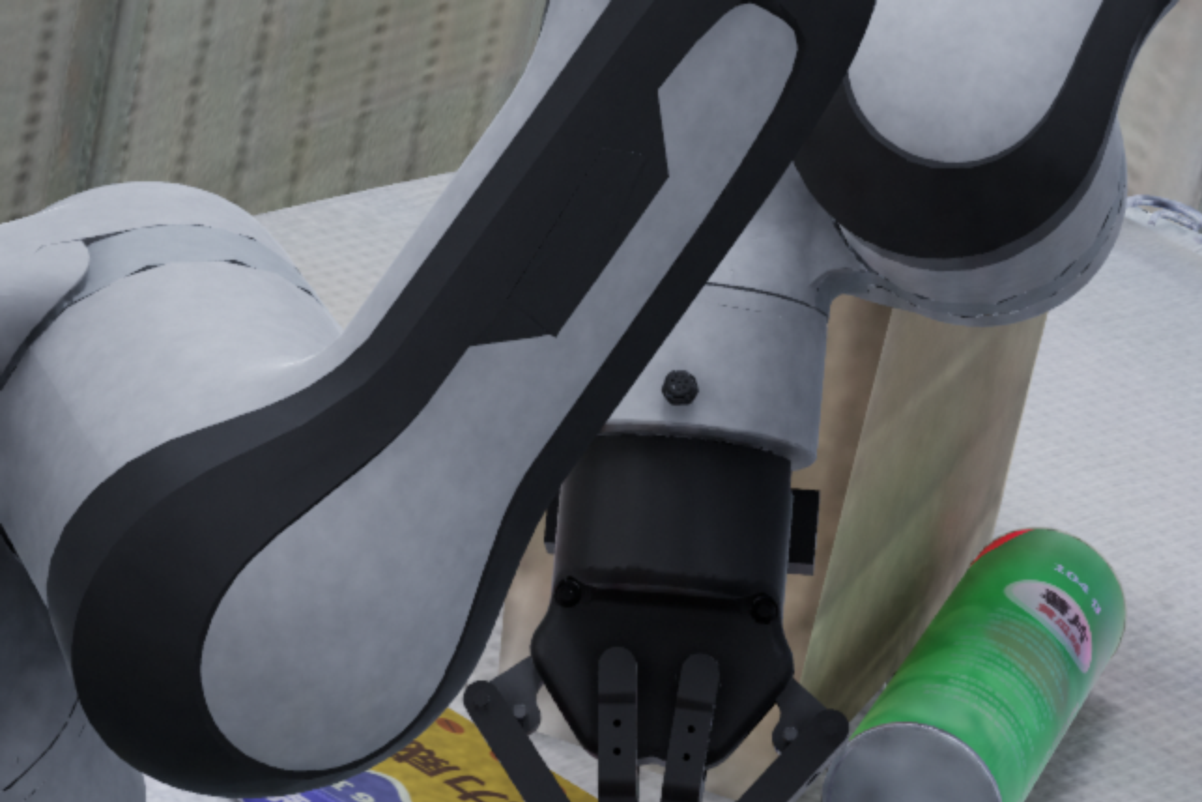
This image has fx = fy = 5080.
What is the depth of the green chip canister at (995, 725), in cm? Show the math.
Real size ≈ 6.3 cm
Endpoints: (905, 661), (1047, 762)
Apparent size = √((1047 - 905)² + (762 - 661)²) = 174 px
Depth = focal length · real size / apparent size = 5080 · 6.3 / 174 = 183.9 cm
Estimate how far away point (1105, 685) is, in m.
2.001
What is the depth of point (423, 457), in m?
1.150
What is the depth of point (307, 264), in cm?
219.1
